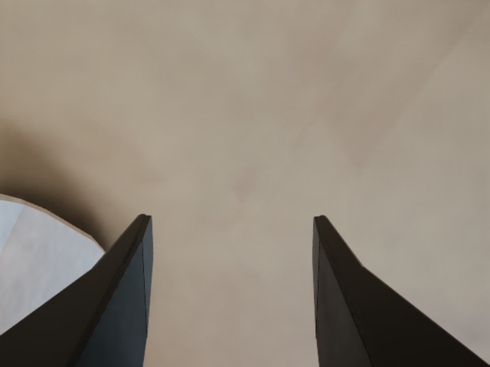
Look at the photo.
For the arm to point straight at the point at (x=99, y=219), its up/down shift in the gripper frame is 0.052 m down.
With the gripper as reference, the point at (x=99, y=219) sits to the left.
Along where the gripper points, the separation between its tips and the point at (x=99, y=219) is 0.149 m.
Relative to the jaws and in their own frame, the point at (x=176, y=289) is 0.035 m left, 0.097 m down and 0.154 m forward.
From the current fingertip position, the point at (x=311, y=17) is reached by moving 0.032 m right, 0.050 m up and 0.135 m forward.
